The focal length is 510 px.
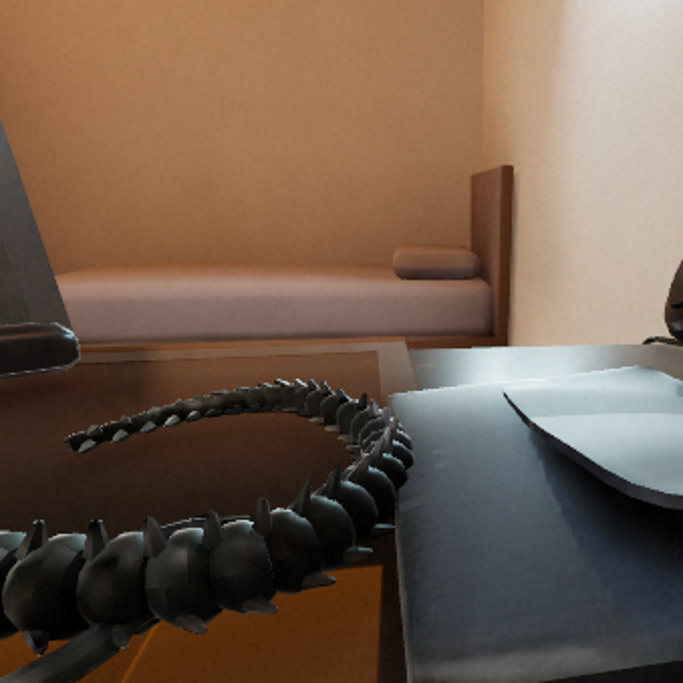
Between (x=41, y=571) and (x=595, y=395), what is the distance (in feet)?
0.426

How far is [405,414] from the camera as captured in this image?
0.521 feet

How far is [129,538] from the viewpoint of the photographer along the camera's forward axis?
0.092 meters

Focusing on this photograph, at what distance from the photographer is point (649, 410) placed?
0.386ft

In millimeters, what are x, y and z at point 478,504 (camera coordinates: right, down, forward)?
(29, 34, 94)

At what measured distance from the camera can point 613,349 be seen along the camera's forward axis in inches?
9.49

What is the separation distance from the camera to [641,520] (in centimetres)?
7.6

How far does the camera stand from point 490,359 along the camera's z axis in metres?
0.240

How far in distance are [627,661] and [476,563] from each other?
0.029m

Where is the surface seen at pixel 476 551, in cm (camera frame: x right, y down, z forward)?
(2.4, 3.7, 7.9)

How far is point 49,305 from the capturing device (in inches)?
34.42

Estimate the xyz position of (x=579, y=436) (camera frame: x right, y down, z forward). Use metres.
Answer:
(0.052, 0.021, 0.096)

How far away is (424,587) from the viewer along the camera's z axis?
7.4 centimetres

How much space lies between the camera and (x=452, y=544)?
0.083 m
